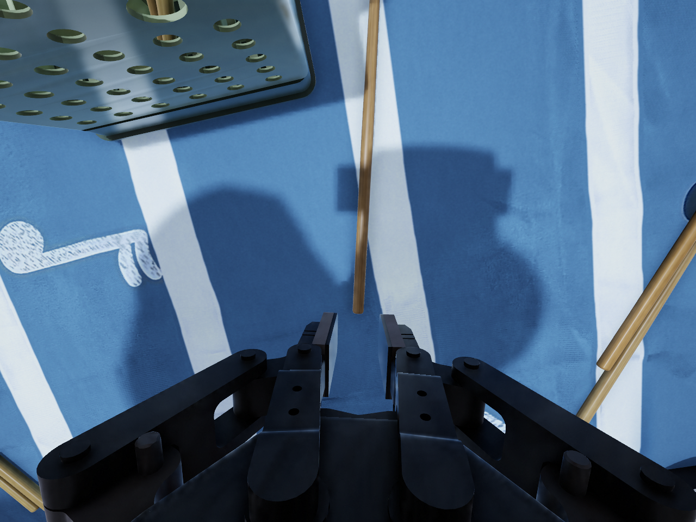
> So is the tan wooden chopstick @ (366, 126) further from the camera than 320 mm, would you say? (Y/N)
N
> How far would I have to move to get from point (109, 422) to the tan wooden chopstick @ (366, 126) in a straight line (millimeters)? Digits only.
168
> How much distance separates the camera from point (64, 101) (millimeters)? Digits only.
129
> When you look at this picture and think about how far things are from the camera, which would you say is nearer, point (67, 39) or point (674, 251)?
point (67, 39)
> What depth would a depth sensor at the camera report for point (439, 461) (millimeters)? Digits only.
58
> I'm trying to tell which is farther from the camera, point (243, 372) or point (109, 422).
point (243, 372)
